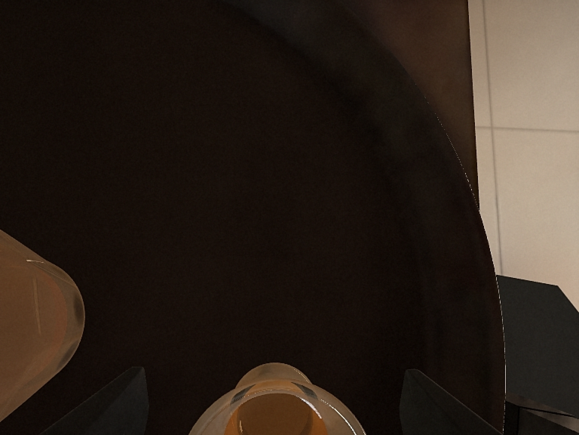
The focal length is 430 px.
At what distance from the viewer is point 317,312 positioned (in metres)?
0.169

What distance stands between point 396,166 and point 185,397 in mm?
123

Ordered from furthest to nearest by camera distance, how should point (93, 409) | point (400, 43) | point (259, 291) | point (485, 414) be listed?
point (400, 43) > point (259, 291) > point (485, 414) > point (93, 409)

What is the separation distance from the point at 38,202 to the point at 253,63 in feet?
0.349

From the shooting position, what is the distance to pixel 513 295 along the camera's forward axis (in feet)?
3.212

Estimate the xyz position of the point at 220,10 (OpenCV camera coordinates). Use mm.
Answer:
(-31, -93, 193)

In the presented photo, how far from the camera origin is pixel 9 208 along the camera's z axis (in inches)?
6.76

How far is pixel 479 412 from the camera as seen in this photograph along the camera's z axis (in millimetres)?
147

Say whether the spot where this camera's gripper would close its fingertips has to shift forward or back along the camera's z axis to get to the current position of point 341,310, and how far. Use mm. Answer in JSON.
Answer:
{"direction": "forward", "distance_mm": 64}

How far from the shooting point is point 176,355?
0.164m

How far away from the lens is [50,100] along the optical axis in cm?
18.1

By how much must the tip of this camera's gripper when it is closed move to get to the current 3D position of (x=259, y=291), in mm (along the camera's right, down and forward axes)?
(-8, -13, 64)

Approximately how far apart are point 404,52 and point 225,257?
0.402ft

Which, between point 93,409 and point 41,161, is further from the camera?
point 41,161

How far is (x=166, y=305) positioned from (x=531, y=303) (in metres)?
1.021

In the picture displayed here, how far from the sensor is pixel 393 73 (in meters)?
0.167

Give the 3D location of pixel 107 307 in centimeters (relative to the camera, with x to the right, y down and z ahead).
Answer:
(-7.0, 3.5, 16.6)

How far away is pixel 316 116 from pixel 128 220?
0.089m

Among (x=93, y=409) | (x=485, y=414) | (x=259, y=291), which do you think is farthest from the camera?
(x=259, y=291)

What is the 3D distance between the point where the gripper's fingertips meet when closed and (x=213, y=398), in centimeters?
6.6

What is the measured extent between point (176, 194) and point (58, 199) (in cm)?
4.7

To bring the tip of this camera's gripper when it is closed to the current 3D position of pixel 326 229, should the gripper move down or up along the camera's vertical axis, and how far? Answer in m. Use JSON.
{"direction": "up", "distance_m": 0.037}

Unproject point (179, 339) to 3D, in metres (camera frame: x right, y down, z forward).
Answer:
(-0.042, 0.047, 0.165)

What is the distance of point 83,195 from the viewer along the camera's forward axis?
0.174 metres

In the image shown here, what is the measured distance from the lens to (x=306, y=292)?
17.0 centimetres

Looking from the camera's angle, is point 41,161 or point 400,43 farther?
point 400,43
